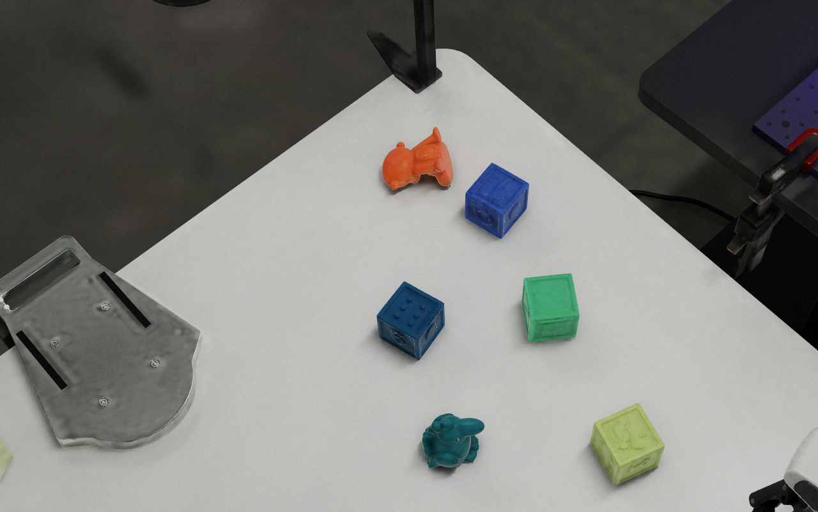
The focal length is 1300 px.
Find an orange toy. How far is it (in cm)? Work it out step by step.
Location: (394, 173)
Opposite edges: (384, 180), (449, 153)
Size in pixels = sqrt((449 - 384)^2 + (180 - 153)^2) = 70 px
Actual size ≈ 8.7 cm
Depth = focal length * actual size / size in pixels = 1300 * 8.7 / 70 = 161.6 cm
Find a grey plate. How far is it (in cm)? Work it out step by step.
Location: (71, 328)
Opposite edges: (32, 382), (165, 307)
Size in pixels = sqrt((165 - 32)^2 + (382 - 307)^2) = 153 px
Actual size ≈ 16.7 cm
Depth = focal length * actual size / size in pixels = 1300 * 16.7 / 153 = 141.9 cm
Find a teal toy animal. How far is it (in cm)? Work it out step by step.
Location: (450, 431)
Opposite edges: (453, 414), (453, 466)
Size in pixels = 466 - 414 = 52 px
Actual size ≈ 5.7 cm
Depth = focal length * actual size / size in pixels = 1300 * 5.7 / 52 = 142.5 cm
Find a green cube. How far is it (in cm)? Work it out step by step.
Location: (542, 317)
Opposite edges: (547, 275), (554, 339)
Size in pixels = sqrt((554 - 547)^2 + (339 - 275)^2) = 64 px
Actual size ≈ 7.4 cm
Depth = focal length * actual size / size in pixels = 1300 * 7.4 / 64 = 150.3 cm
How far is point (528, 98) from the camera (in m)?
2.458
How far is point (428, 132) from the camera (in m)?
1.616
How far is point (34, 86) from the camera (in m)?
2.508
